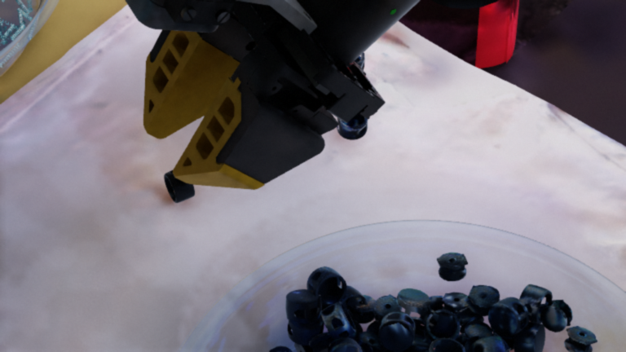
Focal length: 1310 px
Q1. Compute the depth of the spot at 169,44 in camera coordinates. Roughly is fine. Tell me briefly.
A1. About 25 inches from the camera.

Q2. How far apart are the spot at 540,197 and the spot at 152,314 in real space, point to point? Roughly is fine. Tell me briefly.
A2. Somewhere around 8 inches.

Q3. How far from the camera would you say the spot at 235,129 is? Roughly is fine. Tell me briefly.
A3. Roughly 23 inches from the viewpoint.

